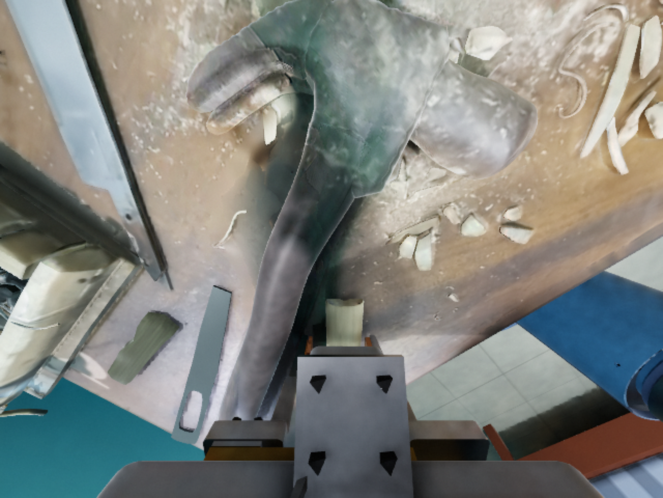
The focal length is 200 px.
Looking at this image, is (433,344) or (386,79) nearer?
(386,79)

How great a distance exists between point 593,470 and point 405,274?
1.72 meters

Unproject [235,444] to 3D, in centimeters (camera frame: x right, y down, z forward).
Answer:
(-3.1, 6.4, 6.6)

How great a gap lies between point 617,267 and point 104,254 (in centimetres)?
163.1

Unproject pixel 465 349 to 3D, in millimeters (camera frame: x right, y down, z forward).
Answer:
(102, 76, 154)

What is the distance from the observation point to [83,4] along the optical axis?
0.09m

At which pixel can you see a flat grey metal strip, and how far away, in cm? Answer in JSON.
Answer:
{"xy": [215, 310], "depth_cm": 14.0}

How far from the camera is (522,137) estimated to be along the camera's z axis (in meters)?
0.08

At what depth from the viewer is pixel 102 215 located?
0.12 metres

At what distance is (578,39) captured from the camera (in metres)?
0.09

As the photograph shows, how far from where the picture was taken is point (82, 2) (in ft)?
0.29

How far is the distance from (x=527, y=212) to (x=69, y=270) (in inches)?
9.78

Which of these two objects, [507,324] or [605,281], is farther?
[605,281]

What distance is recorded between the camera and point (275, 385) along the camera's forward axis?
167 mm

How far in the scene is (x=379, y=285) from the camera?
0.14m

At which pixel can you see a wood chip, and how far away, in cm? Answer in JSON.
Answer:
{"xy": [524, 234], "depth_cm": 12.1}

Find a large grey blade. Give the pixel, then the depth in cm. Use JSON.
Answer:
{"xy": [51, 31], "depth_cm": 9.0}

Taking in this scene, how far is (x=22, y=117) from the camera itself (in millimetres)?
104

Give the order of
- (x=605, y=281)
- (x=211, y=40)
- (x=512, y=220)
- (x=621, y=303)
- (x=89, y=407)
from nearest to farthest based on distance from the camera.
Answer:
(x=211, y=40) < (x=512, y=220) < (x=621, y=303) < (x=605, y=281) < (x=89, y=407)

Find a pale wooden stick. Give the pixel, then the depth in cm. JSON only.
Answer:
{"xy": [350, 316], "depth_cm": 13.3}

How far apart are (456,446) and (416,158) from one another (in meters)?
0.12
